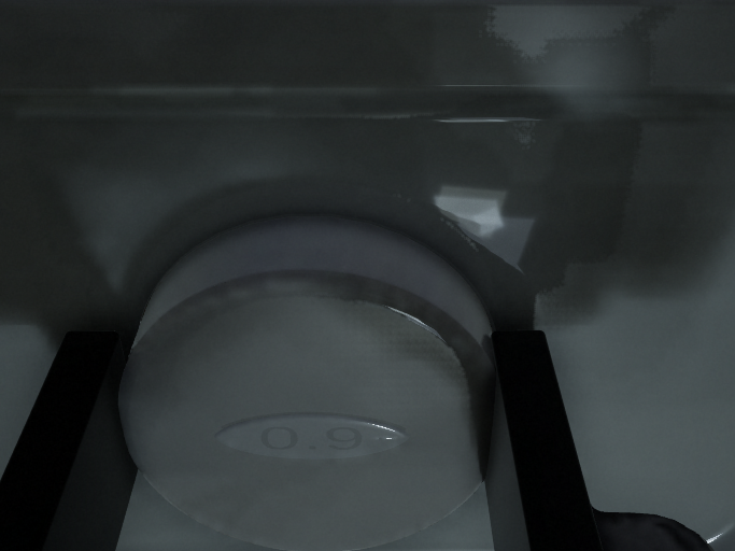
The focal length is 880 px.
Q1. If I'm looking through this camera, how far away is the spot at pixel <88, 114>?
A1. The depth is 101mm.

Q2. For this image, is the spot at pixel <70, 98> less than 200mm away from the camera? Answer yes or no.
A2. Yes.

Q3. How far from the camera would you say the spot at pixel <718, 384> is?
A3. Roughly 123mm from the viewpoint.

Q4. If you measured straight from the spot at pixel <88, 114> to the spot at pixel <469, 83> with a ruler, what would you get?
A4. My estimate is 43mm.

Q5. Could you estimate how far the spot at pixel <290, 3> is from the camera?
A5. The camera is 91mm from the spot at pixel <290, 3>.

